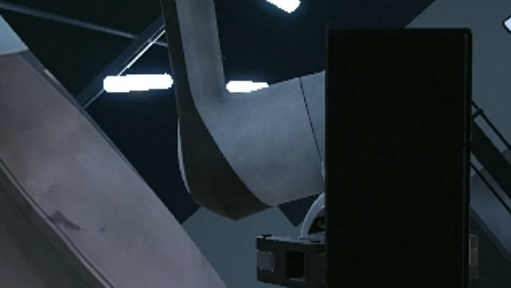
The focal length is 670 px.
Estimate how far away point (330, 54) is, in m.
0.132
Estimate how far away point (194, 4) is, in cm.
48.8
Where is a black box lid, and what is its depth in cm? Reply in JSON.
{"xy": [411, 160], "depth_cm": 13.2}
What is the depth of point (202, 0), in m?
0.493
